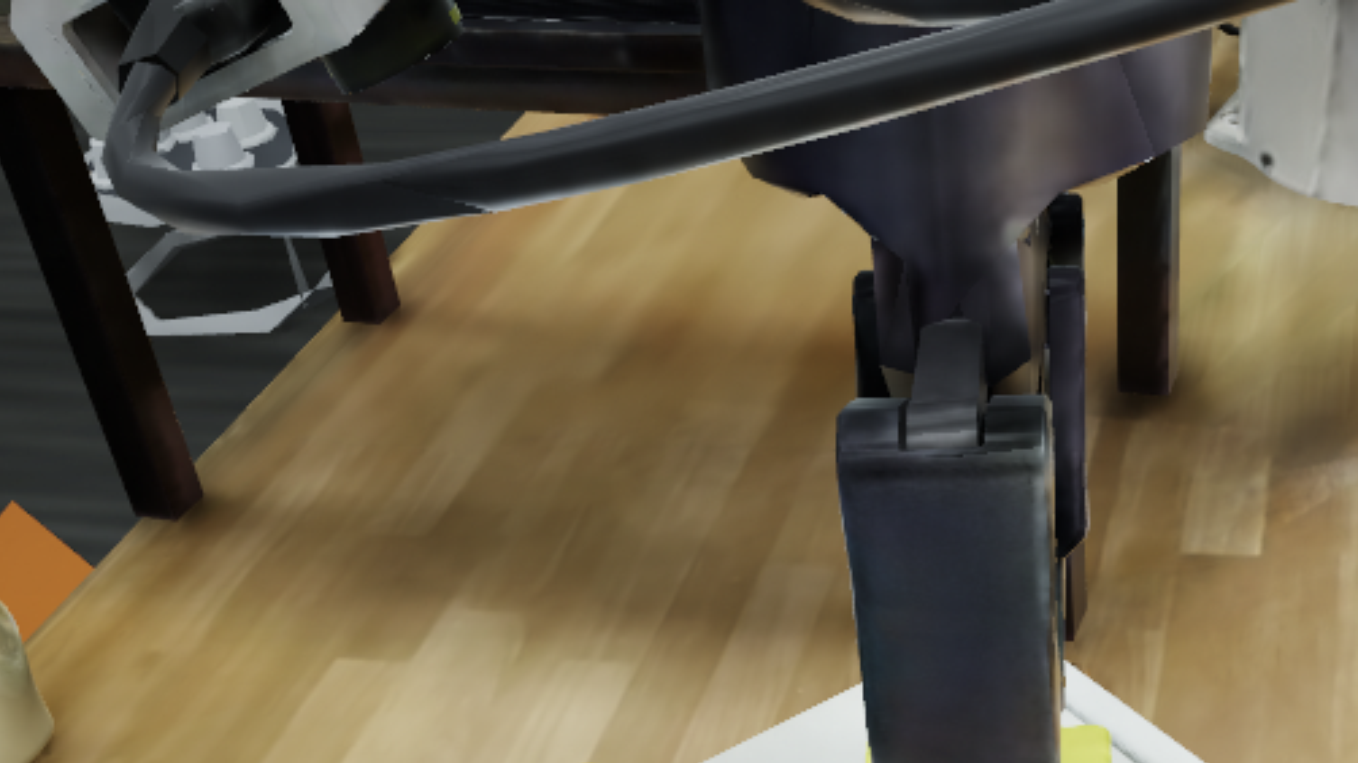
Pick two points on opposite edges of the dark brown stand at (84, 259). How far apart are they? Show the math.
Actual size ≈ 2.6 cm
Opposite edges: (43, 275), (115, 249)
Size in the image = √((115 - 43)² + (275 - 249)²) = 77 px
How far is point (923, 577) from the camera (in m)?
0.250
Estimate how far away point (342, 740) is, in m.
0.618
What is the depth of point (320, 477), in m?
0.756
